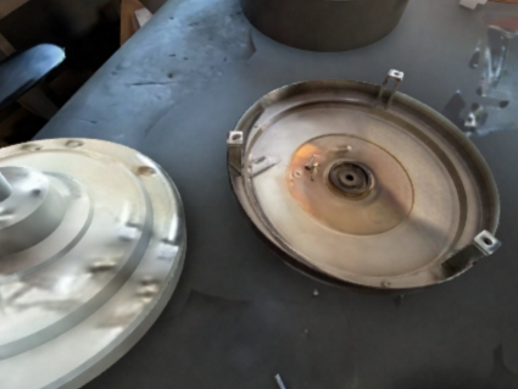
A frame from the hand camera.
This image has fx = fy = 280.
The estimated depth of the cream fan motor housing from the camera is 0.142 m.
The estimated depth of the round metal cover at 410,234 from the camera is 0.215 m.
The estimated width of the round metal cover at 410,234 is 0.207 m.
